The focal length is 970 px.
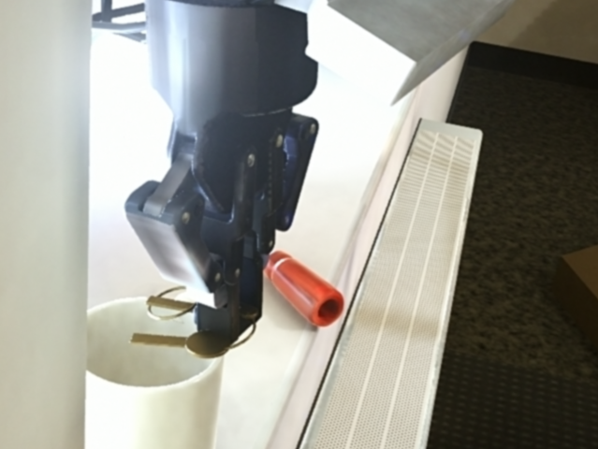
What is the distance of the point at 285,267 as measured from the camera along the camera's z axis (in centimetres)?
78.3

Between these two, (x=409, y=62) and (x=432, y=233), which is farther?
(x=432, y=233)

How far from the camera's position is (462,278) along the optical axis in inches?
95.08

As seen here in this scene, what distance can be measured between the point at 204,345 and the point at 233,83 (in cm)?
13.8

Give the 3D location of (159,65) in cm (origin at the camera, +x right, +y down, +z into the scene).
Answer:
(-5.8, -6.6, 40.4)

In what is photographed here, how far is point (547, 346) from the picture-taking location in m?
2.19

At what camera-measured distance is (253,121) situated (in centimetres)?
43.5

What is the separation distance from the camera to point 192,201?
40.0 cm

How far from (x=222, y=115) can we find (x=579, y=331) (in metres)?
2.01

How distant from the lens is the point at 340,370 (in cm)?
100.0

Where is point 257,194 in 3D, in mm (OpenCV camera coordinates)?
(-19, -14, 458)

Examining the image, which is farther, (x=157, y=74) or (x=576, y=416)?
(x=576, y=416)

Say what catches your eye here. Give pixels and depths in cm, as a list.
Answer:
- red screwdriver [328, 309]: 76.6 cm
- keys [221, 343]: 46.9 cm

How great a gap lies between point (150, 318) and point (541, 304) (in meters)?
1.89

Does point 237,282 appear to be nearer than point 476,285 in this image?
Yes

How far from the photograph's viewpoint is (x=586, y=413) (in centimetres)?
199.0

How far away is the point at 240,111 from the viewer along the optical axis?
39.9cm

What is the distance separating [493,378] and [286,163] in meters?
1.66
